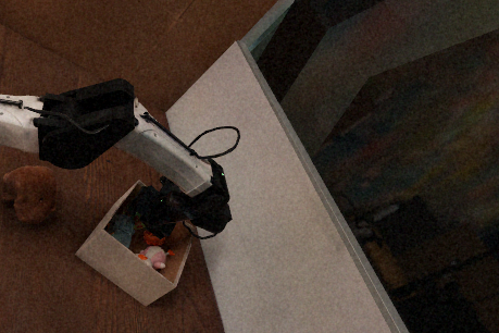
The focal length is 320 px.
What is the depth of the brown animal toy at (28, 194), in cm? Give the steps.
Real size ≈ 10.6 cm
Endpoints: (28, 165), (28, 223)
Apparent size = 223 - 165 = 58 px
Depth = focal length * real size / apparent size = 320 * 10.6 / 58 = 58.5 cm
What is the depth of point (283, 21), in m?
0.992
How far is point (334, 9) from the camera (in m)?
0.877
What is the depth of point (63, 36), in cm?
89.5
